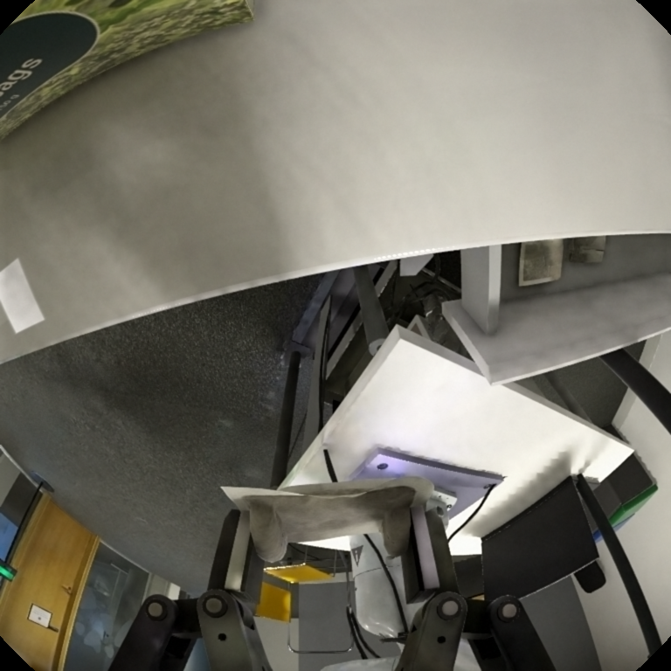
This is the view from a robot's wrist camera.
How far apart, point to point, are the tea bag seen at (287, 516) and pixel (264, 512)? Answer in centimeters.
1.0 centimeters

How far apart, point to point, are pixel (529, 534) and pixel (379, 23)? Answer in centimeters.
91.6 centimeters

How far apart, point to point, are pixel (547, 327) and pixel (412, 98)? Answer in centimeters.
30.4 centimeters

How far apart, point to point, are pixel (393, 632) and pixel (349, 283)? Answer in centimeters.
95.1 centimeters

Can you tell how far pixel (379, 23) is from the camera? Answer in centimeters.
8.3 centimeters

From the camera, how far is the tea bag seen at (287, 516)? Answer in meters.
0.091 meters

